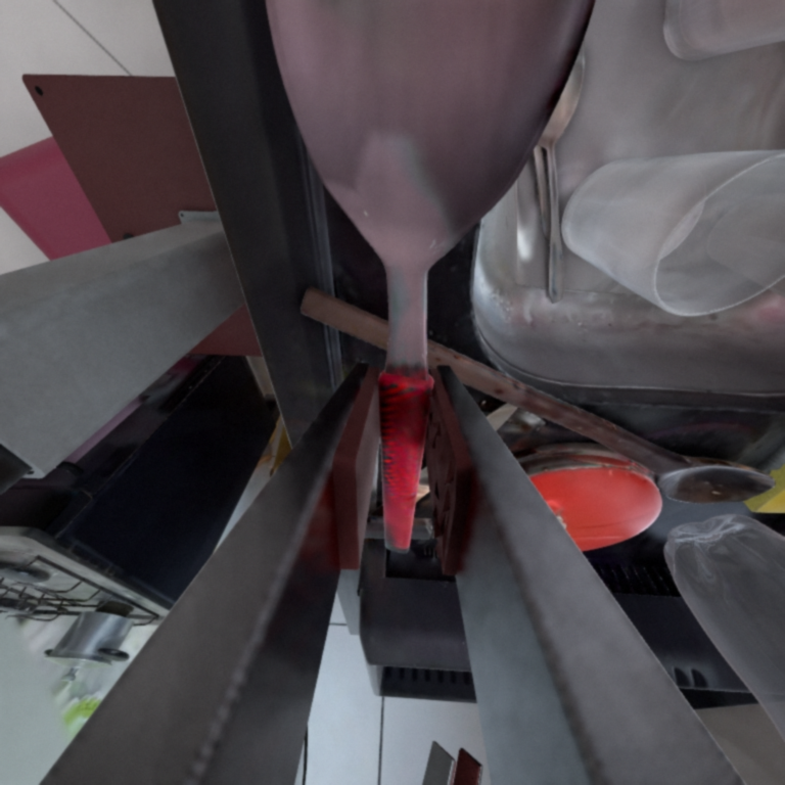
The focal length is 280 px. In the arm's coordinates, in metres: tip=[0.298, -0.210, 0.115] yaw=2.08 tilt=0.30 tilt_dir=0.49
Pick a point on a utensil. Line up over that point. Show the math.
Utensil: pixel (542, 193)
Where the gripper would land: (405, 284)
Offset right in the picture ≈ 0.103 m
Offset up in the picture ≈ 0.035 m
Picture right, in the arm's axes = (cos(yaw), sin(yaw)) = (cos(2.08), sin(2.08)) = (-0.487, 0.873)
Picture up, in the arm's axes = (-sin(yaw), cos(yaw)) = (-0.873, -0.487)
Move = offset right × picture right + offset up × picture up = 0.103 × (-0.487, 0.873) + 0.035 × (-0.873, -0.487) = (-0.081, 0.073) m
Goal = tip + move = (0.298, -0.210) + (-0.081, 0.073) = (0.217, -0.137) m
Distance to move = √((-0.081)² + 0.073²) = 0.109 m
Lined up before moving (within 0.02 m)? 0.109 ≥ 0.02, so no
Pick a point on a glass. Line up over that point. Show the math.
Glass: pixel (683, 234)
Where the gripper would land: (405, 284)
Offset right in the picture ≈ 0.184 m
Offset up in the picture ≈ 0.016 m
Picture right, in the arm's axes = (cos(yaw), sin(yaw)) = (cos(2.08), sin(2.08)) = (-0.487, 0.873)
Picture up, in the arm's axes = (-sin(yaw), cos(yaw)) = (-0.873, -0.487)
Move = offset right × picture right + offset up × picture up = 0.184 × (-0.487, 0.873) + 0.016 × (-0.873, -0.487) = (-0.104, 0.153) m
Goal = tip + move = (0.298, -0.210) + (-0.104, 0.153) = (0.194, -0.057) m
Distance to move = √((-0.104)² + 0.153²) = 0.185 m
Lined up before moving (within 0.02 m)? 0.185 ≥ 0.02, so no
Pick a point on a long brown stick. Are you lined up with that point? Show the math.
Long brown stick: pixel (666, 464)
Where the gripper would land: (405, 284)
Offset right in the picture ≈ 0.200 m
Offset up in the picture ≈ -0.121 m
Picture right, in the arm's axes = (cos(yaw), sin(yaw)) = (cos(2.08), sin(2.08)) = (-0.487, 0.873)
Picture up, in the arm's axes = (-sin(yaw), cos(yaw)) = (-0.873, -0.487)
Move = offset right × picture right + offset up × picture up = 0.200 × (-0.487, 0.873) + (-0.121) × (-0.873, -0.487) = (0.008, 0.234) m
Goal = tip + move = (0.298, -0.210) + (0.008, 0.234) = (0.306, 0.024) m
Distance to move = √(0.008² + 0.234²) = 0.234 m
Lined up (within 0.02 m)? 0.234 ≥ 0.02, so no
